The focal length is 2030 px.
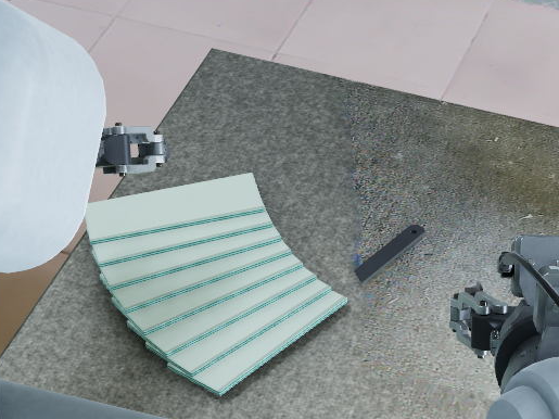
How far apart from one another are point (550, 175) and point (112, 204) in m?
0.419

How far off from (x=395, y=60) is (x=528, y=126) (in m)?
1.346

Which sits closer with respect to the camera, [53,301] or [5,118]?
[5,118]

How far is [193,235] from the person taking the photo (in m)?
1.839

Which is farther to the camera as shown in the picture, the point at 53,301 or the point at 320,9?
the point at 320,9

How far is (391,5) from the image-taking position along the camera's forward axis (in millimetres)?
3454

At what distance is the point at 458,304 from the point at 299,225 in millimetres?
411

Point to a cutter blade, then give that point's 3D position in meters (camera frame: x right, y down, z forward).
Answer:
[391,252], at (0.102, 0.039, 1.849)

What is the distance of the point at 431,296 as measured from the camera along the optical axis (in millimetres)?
1808

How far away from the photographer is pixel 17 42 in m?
0.863

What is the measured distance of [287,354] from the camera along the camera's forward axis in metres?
1.750

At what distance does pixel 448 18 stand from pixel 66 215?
254.3cm

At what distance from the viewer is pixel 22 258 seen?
92.6 centimetres

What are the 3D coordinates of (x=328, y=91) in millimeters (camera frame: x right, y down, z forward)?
(49, -118, 2040)

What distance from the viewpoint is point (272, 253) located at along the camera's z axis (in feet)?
5.967

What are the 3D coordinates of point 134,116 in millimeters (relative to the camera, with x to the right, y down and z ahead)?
(-230, -147, 3211)

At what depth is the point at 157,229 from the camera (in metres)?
1.846

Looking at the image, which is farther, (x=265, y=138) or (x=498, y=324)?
(x=265, y=138)
